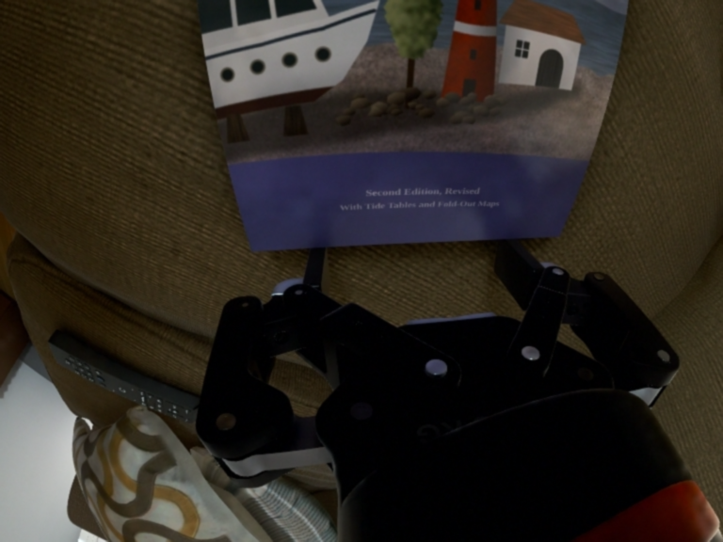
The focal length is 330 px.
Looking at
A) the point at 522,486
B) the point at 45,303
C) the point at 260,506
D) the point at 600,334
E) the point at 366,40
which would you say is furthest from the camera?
the point at 260,506

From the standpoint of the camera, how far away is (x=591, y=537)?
2.1cm

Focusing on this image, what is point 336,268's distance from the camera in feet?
0.574

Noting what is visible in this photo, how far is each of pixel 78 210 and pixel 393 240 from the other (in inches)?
7.23

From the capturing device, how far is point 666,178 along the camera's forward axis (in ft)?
0.422

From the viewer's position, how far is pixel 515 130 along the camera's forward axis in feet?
0.352

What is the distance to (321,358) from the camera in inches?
4.49

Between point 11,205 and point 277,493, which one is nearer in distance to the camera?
point 11,205

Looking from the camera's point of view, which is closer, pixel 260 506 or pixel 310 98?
pixel 310 98

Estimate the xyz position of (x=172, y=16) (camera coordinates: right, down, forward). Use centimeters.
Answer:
(-6.9, -9.4, 8.0)

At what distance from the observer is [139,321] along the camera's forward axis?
0.810 feet

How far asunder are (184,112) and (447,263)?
15.0 centimetres

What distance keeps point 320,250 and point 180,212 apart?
0.257 ft

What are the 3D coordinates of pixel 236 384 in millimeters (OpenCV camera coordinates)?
(-31, 29, 75)

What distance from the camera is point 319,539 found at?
400 mm

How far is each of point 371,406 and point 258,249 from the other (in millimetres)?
98

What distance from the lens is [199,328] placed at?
252mm

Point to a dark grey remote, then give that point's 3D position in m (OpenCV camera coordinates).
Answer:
(123, 386), at (-0.229, 0.111, 0.244)
